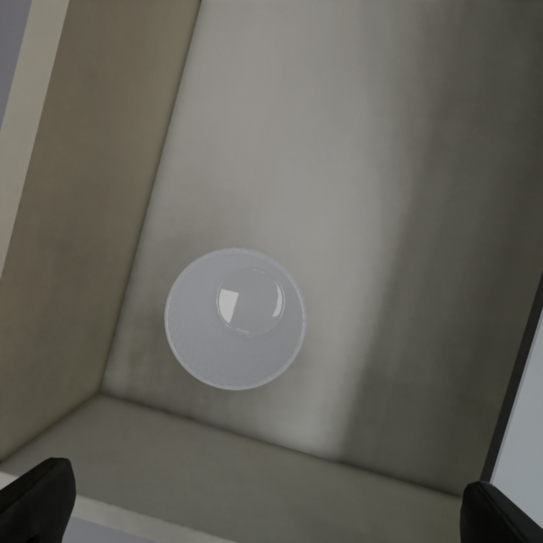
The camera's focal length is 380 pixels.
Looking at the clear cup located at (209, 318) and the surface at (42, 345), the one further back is the clear cup located at (209, 318).
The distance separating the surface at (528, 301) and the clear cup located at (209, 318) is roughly 0.248 m.
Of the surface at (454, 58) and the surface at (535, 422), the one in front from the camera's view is the surface at (535, 422).
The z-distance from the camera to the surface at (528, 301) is 0.300 m.
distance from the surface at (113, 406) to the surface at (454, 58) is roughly 0.379 m
